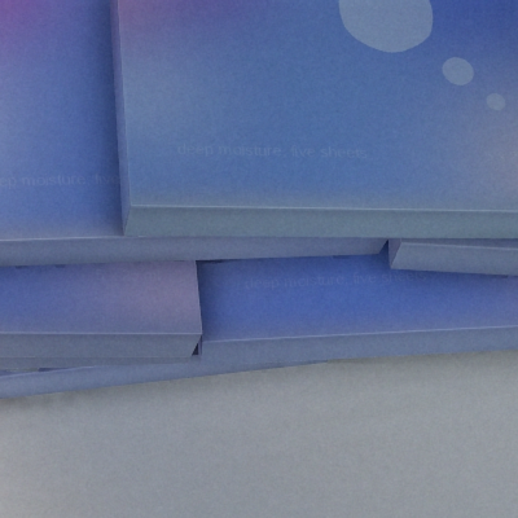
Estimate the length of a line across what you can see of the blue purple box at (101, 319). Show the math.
True span: about 2.9 cm
Endpoints: (101, 263), (101, 357)
Span in the image = 357 - 263 = 94 px
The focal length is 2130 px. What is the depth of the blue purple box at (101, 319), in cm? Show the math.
Depth = focal length * true span / span in the image = 2130 * 2.9 / 94 = 65.7 cm
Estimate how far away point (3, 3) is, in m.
0.665
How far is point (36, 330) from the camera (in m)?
0.640
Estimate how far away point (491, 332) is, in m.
0.683
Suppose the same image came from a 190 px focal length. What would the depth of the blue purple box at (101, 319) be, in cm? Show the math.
Depth = focal length * true span / span in the image = 190 * 2.9 / 94 = 5.9 cm
